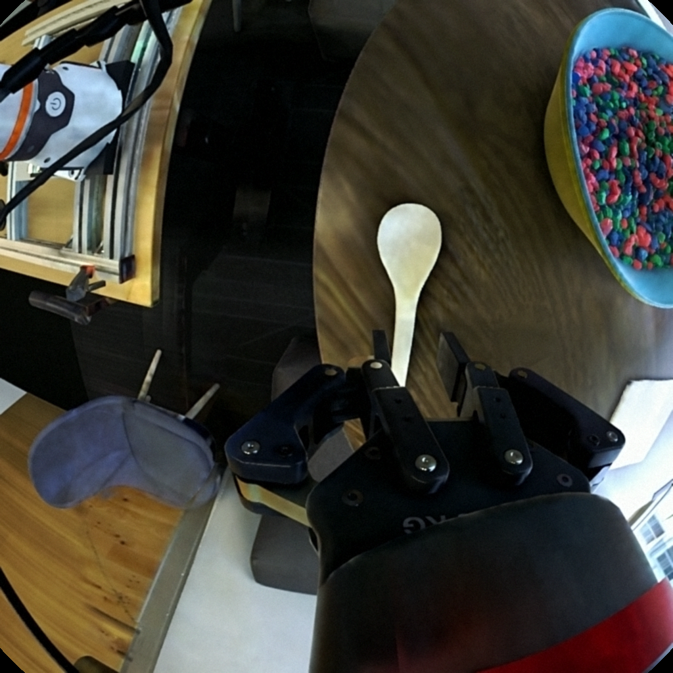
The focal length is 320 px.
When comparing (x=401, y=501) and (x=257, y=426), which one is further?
(x=257, y=426)

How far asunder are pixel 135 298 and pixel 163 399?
4.488 feet

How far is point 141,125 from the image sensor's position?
12.61 inches

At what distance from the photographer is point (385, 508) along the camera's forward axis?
6.6 cm

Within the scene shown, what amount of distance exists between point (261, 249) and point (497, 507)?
128.2 cm

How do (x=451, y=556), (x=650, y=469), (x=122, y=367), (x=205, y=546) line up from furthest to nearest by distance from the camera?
(x=122, y=367) > (x=205, y=546) > (x=650, y=469) > (x=451, y=556)

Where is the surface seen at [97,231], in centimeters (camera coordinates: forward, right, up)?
(39.2, -38.9, 17.2)

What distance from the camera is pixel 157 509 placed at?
1335 millimetres

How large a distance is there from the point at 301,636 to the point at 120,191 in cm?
157.0

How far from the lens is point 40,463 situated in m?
0.86

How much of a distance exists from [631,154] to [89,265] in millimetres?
629

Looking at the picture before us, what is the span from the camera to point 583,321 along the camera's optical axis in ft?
0.62

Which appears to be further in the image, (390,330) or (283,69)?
(283,69)

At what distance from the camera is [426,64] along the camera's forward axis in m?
0.13

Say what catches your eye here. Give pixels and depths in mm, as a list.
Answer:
- chair (58, 470): 972 mm
- bowl (653, 284): 121 mm
- white spoon (399, 236): 178 mm

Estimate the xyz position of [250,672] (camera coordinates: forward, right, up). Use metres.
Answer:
(0.697, -0.338, -1.313)

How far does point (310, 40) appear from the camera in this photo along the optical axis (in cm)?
85.2

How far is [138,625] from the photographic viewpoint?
734 millimetres
